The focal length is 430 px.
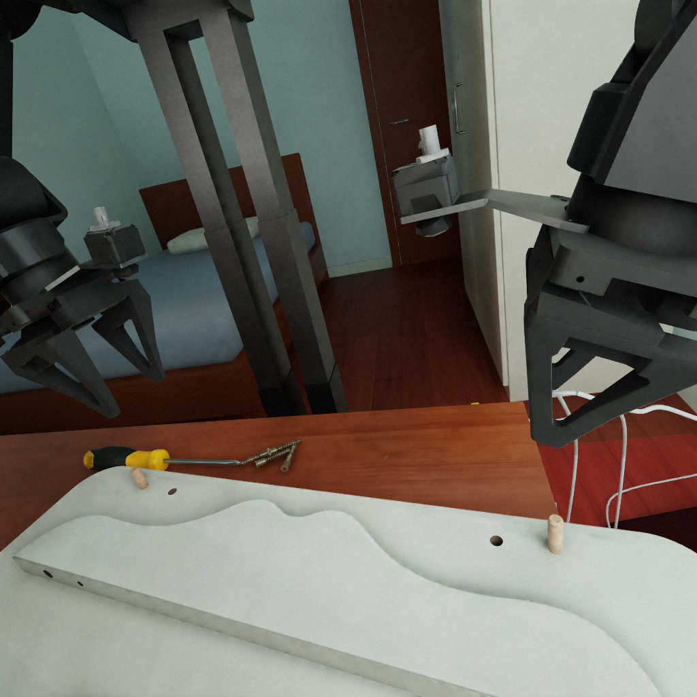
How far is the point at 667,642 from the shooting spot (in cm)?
19.6

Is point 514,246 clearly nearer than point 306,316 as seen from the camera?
No

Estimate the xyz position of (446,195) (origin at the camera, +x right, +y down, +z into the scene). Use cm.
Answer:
(4.3, -6.7, 18.9)

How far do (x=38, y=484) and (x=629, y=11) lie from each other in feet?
5.071

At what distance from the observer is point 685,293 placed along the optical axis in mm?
141

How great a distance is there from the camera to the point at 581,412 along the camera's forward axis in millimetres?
197

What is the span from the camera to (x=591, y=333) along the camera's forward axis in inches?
6.32

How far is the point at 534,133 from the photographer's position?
118.4 centimetres

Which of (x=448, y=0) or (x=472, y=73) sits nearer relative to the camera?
(x=472, y=73)

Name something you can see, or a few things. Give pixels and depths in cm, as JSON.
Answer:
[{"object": "wavy panel", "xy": [338, 578], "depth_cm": 23.9}, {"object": "yellow black screwdriver", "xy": [119, 456], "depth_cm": 51.2}]

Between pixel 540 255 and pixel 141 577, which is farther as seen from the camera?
pixel 141 577

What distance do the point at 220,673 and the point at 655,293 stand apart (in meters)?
0.278

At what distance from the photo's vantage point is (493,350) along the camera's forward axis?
1.702m

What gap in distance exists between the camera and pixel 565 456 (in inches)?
51.58

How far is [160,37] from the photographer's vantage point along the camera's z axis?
57.6cm

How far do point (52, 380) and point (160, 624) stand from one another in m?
0.197

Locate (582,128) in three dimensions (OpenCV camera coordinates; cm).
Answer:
(9.1, -8.5, 16.6)

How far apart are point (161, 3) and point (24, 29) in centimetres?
17.3
